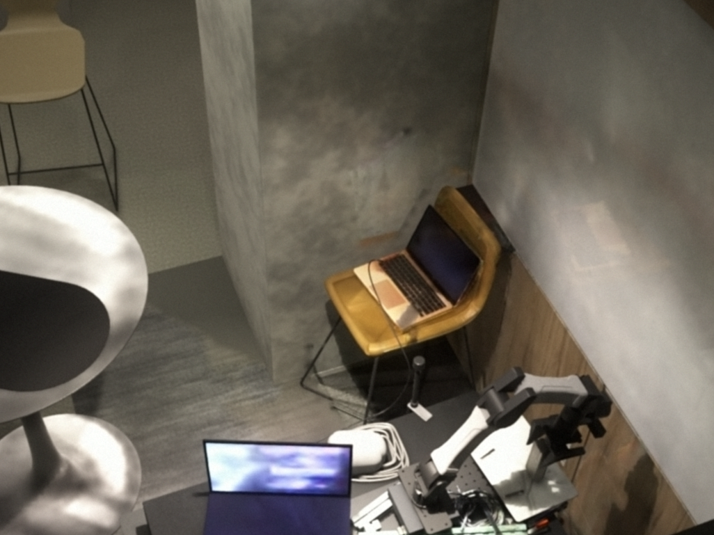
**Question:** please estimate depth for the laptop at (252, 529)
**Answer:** 251 centimetres

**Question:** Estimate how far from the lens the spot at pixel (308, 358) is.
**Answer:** 400 centimetres

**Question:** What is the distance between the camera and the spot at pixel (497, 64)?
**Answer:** 313 centimetres

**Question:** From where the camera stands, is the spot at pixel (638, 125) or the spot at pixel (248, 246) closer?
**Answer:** the spot at pixel (638, 125)

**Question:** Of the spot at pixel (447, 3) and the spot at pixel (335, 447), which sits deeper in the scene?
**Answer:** the spot at pixel (447, 3)

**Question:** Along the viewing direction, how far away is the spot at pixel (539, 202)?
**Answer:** 310 centimetres

